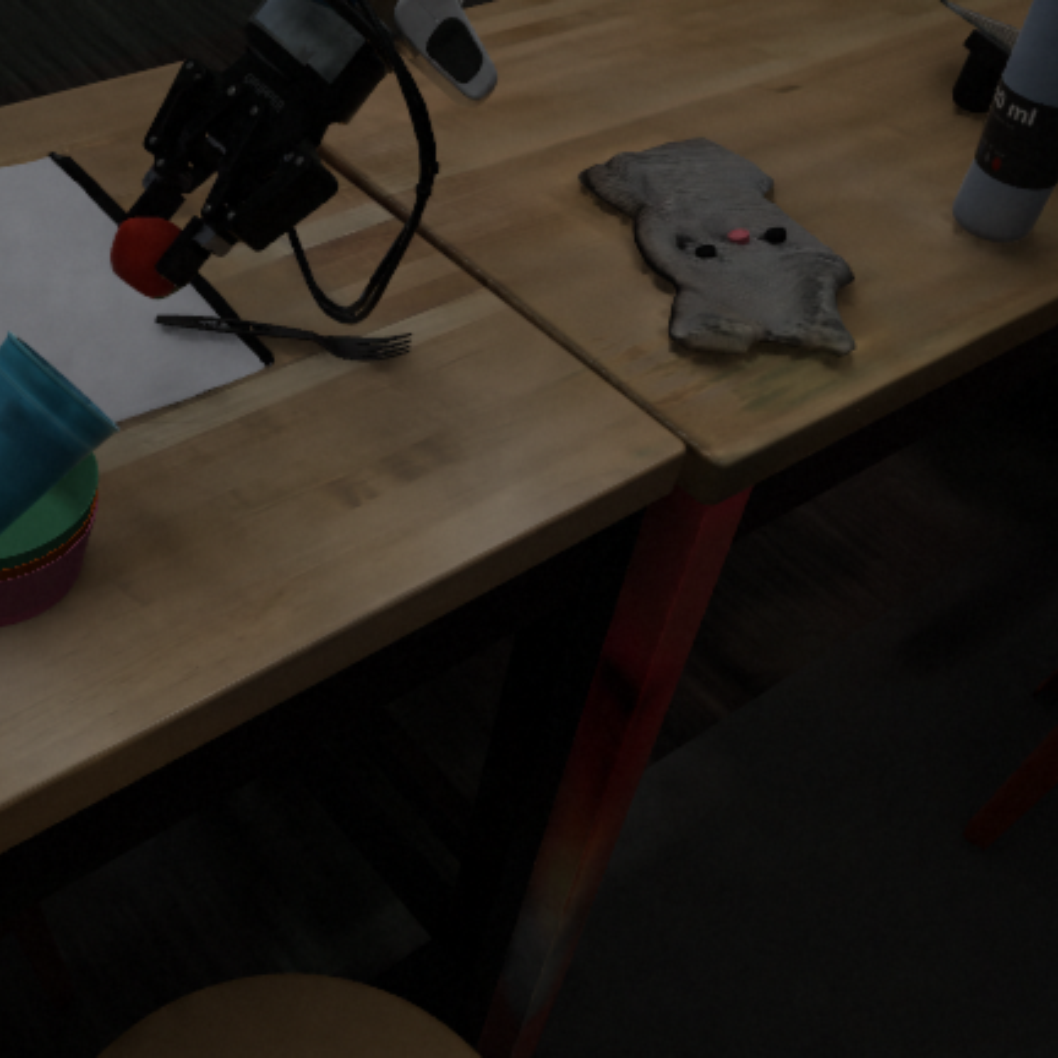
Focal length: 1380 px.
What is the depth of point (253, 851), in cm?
179.5
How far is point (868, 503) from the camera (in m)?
2.37
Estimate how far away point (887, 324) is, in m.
1.01
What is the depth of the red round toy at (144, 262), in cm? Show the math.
Real size ≈ 4.1 cm
Edge pixels: (143, 293), (146, 218)
Apparent size = √((146 − 143)² + (293 − 218)²) = 75 px
Depth = focal length × real size ÷ apparent size = 1380 × 4.1 ÷ 75 = 75.4 cm
